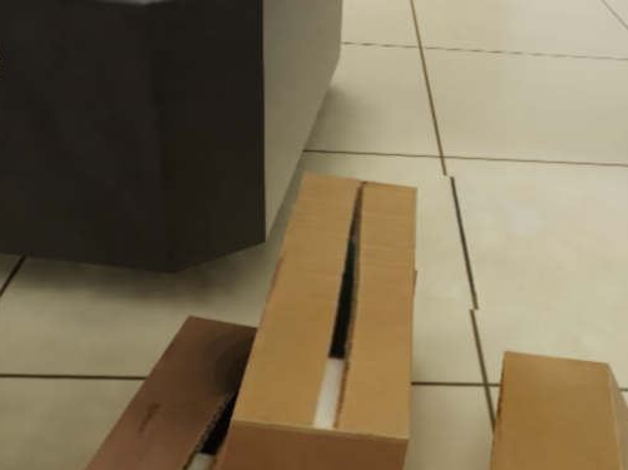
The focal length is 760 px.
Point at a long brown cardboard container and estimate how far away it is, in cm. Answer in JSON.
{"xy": [346, 429], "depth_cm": 35.7}
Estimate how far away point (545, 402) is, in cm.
50.9
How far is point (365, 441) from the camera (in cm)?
36.0
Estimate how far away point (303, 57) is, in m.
0.743
